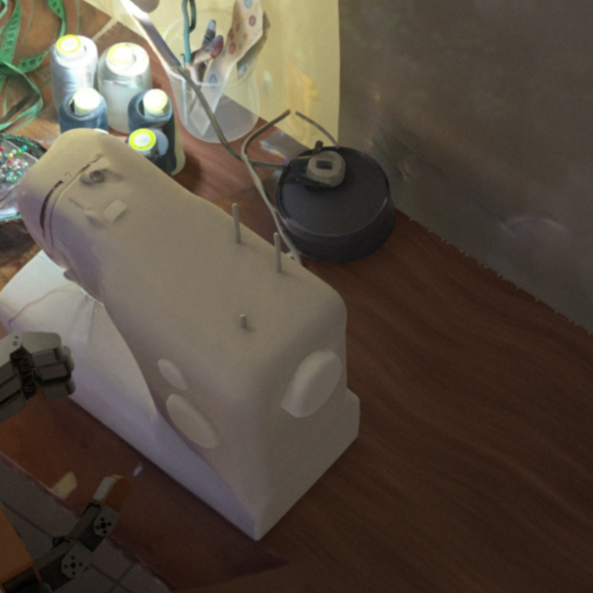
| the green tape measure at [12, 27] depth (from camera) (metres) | 2.44 |
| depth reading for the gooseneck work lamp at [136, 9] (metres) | 2.19 |
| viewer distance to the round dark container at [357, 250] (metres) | 2.25 |
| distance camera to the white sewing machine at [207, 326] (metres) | 1.88 |
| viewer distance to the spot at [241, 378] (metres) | 1.86 |
